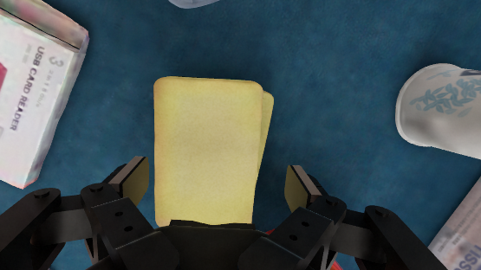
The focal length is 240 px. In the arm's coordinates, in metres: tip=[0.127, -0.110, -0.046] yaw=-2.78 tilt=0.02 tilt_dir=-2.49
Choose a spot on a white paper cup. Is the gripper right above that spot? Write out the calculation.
White paper cup: at (471, 99)
Going straight down, the gripper lands at: (218, 163)
Offset right in the image ≈ 0.164 m
Offset up in the image ≈ 0.055 m
Image right, in the arm's axes = (cos(yaw), sin(yaw)) = (cos(-2.78), sin(-2.78)) = (-0.935, -0.354)
Image up, in the arm's axes = (-sin(yaw), cos(yaw)) = (0.354, -0.935)
Move = offset right × image right + offset up × image up = 0.164 × (-0.935, -0.354) + 0.055 × (0.354, -0.935) = (-0.134, -0.109) m
New position = tip + move = (0.127, -0.110) + (-0.134, -0.109) = (-0.007, -0.219) m
Distance to move = √((-0.134)² + (-0.109)²) = 0.173 m
Lined up (within 0.02 m)? 0.173 ≥ 0.02, so no
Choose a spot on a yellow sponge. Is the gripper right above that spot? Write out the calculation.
Yellow sponge: at (212, 172)
Going straight down, the gripper lands at: (218, 163)
Offset right in the image ≈ -0.003 m
Offset up in the image ≈ -0.007 m
Image right, in the arm's axes = (cos(yaw), sin(yaw)) = (cos(-2.78), sin(-2.78)) = (-0.935, -0.354)
Image up, in the arm's axes = (-sin(yaw), cos(yaw)) = (0.354, -0.935)
Move = offset right × image right + offset up × image up = -0.003 × (-0.935, -0.354) + (-0.007) × (0.354, -0.935) = (0.000, 0.008) m
New position = tip + move = (0.127, -0.110) + (0.000, 0.008) = (0.127, -0.102) m
Distance to move = √(0.000² + 0.008²) = 0.008 m
Lined up (within 0.02 m)? 0.008 < 0.02, so yes
